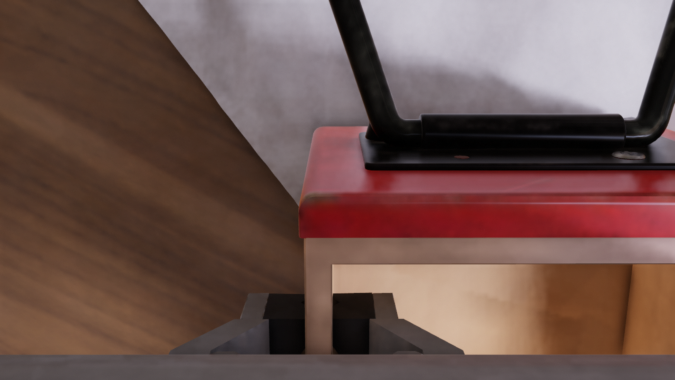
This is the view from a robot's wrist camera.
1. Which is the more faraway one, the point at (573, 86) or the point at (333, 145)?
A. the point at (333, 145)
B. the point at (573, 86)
B.
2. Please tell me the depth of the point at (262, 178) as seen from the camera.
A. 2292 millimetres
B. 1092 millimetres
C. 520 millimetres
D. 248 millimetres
D.
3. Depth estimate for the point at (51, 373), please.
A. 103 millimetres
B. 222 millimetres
A.
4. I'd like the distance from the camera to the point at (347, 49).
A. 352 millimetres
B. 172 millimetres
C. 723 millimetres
B.
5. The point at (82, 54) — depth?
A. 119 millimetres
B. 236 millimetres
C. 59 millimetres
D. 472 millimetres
B.
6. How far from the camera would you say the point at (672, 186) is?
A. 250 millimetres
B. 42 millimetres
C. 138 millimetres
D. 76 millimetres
C.
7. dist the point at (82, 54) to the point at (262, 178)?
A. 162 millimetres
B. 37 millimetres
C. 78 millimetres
C.
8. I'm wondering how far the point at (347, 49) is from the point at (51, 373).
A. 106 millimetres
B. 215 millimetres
A.
